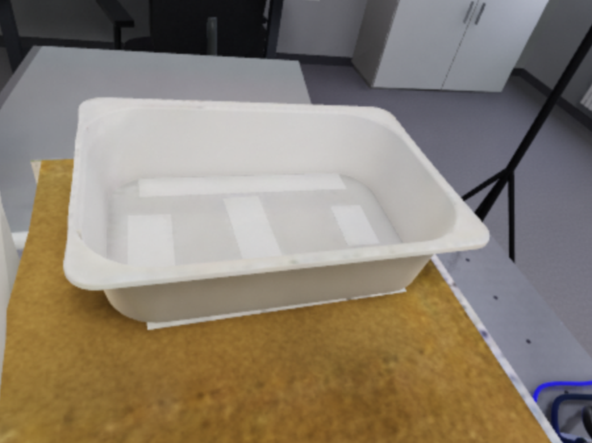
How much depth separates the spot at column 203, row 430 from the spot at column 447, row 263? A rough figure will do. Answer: 0.50 m
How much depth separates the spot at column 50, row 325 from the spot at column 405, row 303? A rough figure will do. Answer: 0.09 m
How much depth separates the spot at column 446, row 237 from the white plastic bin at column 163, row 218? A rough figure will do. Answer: 0.09 m
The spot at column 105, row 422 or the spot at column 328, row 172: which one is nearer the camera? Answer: the spot at column 105, row 422
